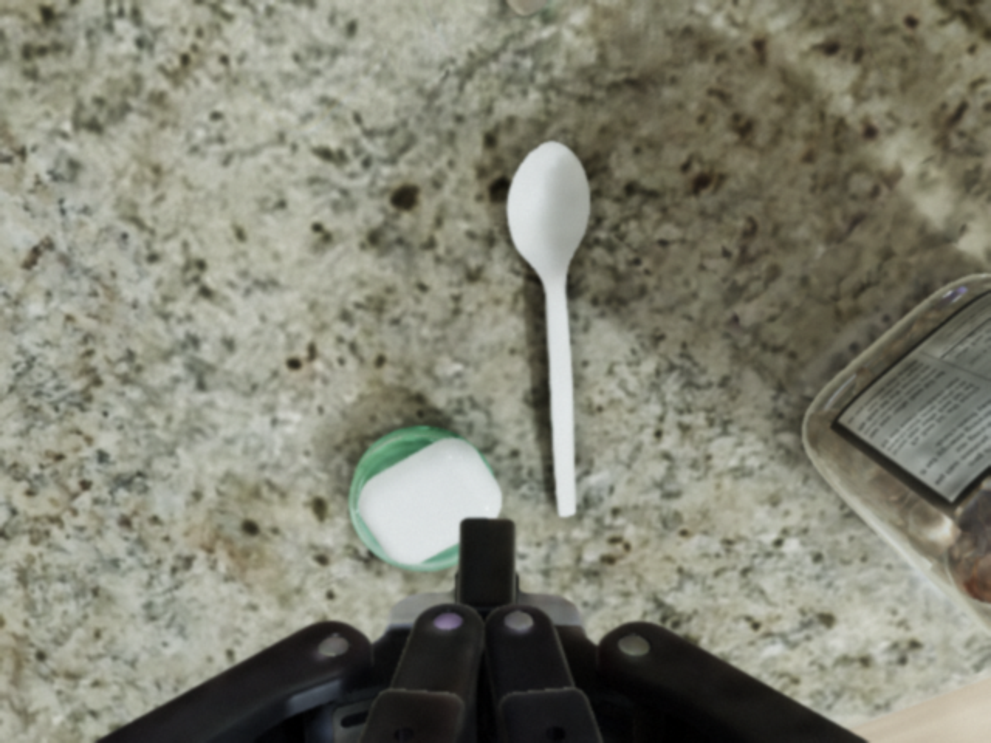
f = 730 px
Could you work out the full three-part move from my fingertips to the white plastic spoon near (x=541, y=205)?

Along the gripper's own axes, the white plastic spoon near (x=541, y=205) is offset from the fingertips by 0.8 in right, 2.8 in up and 6.7 in forward.

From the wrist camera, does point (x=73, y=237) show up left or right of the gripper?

The lateral correction needed for point (x=73, y=237) is to the left.

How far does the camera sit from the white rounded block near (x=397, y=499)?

Looking through the camera, the white rounded block near (x=397, y=499) is about 12.3 in away.

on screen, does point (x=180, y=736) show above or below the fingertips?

Point (x=180, y=736) appears below the fingertips in the image.

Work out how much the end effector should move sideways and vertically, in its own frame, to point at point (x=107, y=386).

The in-plane displacement from the gripper axis to point (x=107, y=386) amounts to 7.1 in left and 0.5 in down.

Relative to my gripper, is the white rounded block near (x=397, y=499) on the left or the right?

For alignment with the white rounded block near (x=397, y=499), the direction of travel is left.

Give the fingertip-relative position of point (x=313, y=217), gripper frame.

Measured from the fingertips in the gripper frame, point (x=313, y=217) lies 3.1 in left, 2.6 in up and 7.0 in forward.

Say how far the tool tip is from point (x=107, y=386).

From the fingertips, the distance to point (x=107, y=386) comes to 10.0 in.

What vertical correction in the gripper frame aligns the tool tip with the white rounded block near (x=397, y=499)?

For the arm to point straight at the white rounded block near (x=397, y=499), its up/down shift in gripper coordinates is 2.0 in down.

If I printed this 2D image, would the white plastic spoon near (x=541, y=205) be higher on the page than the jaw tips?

Yes.

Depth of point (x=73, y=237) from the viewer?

Point (x=73, y=237) has a depth from the camera of 12.8 in.

